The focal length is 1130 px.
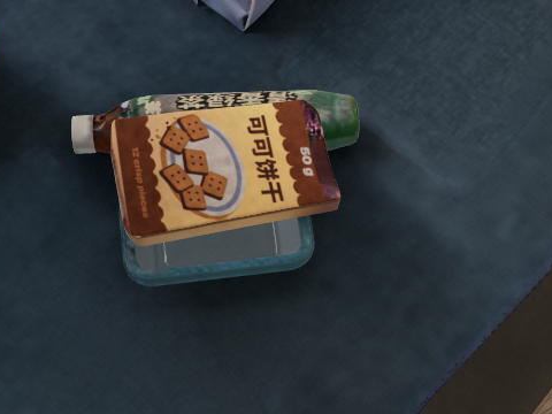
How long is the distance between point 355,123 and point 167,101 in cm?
15.0

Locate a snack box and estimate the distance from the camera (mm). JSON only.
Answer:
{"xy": [158, 198], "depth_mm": 825}

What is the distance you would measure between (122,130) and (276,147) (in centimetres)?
11.6

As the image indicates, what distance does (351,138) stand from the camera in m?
0.902

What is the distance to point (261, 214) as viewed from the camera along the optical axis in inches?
32.52

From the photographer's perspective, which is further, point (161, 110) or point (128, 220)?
point (161, 110)

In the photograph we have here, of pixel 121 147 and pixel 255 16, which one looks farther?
pixel 255 16

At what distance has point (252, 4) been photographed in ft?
3.072

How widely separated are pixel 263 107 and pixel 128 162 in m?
0.111

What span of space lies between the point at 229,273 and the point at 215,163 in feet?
0.268

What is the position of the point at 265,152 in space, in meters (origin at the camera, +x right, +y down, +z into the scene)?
(-0.008, -0.041, 0.844)

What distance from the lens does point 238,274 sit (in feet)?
2.750

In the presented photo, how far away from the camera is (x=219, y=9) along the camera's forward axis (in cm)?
96.9

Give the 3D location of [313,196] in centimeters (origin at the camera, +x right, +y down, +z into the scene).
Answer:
(2.7, -0.8, 83.0)

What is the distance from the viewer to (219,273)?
32.83 inches

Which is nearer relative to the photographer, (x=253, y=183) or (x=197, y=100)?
(x=253, y=183)

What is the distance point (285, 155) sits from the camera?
0.844m

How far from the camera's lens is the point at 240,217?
2.704 feet
